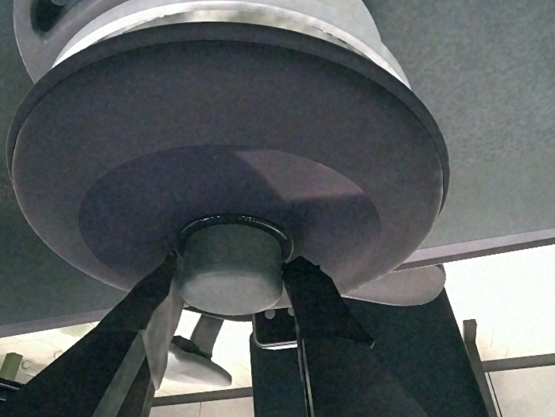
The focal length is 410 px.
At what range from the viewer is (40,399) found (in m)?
0.071

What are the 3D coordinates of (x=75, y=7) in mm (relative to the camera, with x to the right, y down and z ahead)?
(-49, -48, 100)

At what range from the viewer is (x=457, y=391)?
0.548 metres

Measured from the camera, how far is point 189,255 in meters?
0.104

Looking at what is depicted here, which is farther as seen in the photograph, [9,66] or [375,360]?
[9,66]

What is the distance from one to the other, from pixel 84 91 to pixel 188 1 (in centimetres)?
3.0

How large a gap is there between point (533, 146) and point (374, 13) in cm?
11.7

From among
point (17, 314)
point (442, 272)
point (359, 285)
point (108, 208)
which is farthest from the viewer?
point (442, 272)

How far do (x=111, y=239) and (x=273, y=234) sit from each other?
0.044m

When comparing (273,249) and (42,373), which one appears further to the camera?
(273,249)

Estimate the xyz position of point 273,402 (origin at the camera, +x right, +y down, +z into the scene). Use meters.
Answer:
(-0.009, 0.397, 0.853)

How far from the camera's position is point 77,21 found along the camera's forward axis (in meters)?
0.101

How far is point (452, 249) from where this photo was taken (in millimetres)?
290

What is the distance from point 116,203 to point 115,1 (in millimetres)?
47

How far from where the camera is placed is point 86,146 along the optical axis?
86 mm

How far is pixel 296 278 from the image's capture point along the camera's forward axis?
0.332ft

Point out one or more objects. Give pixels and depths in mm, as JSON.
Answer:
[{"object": "cookware", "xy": [136, 137], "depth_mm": 83}]

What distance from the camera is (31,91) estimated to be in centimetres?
8.6
